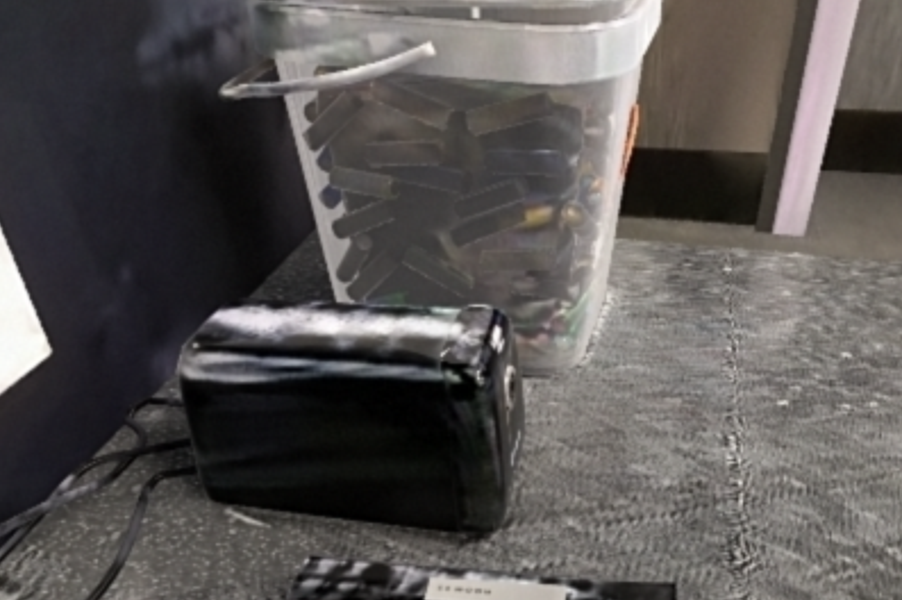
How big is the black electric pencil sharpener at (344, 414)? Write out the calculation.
True size ~ 17.3 cm
Opposite edges: (184, 410), (524, 420)
Apparent size = sqrt((524 - 184)**2 + (420 - 410)**2) = 340 px
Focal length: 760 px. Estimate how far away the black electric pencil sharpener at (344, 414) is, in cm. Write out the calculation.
Depth = focal length * true size / apparent size = 760 * 17.3 / 340 = 38.7 cm
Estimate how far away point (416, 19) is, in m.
0.382
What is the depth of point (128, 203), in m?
0.458
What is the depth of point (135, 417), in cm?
48.4
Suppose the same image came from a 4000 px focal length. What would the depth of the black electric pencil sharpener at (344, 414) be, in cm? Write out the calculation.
Depth = focal length * true size / apparent size = 4000 * 17.3 / 340 = 203.5 cm
